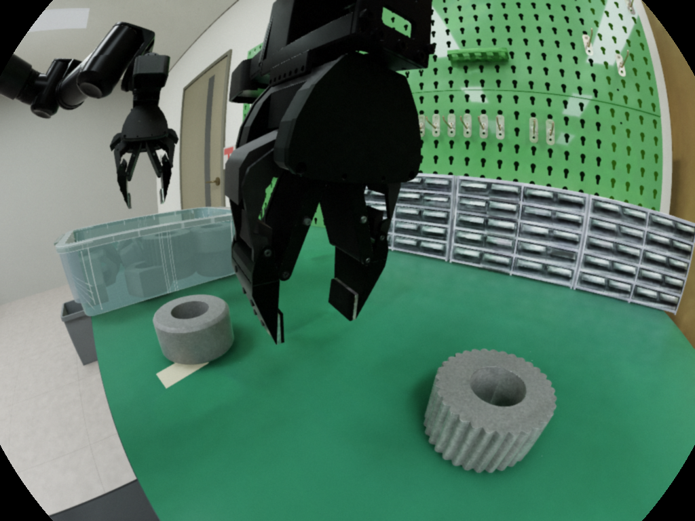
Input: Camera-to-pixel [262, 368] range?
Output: About 273 millimetres
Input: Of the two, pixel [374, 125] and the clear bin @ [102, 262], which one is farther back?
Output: The clear bin @ [102, 262]
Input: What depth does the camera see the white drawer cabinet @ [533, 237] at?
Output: About 521 millimetres
